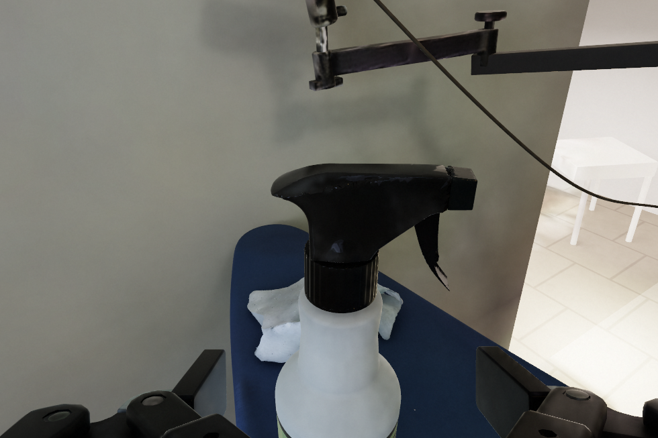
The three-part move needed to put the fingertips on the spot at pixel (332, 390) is 6 mm left, 29 mm down and 41 mm forward.
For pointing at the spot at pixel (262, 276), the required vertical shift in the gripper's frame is down.
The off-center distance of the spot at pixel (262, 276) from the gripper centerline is 84 mm left.
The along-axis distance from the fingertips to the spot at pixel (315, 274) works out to 20 mm.
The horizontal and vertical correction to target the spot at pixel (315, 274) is 13 mm left and 29 mm up.
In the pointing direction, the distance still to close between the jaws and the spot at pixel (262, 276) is 356 mm.
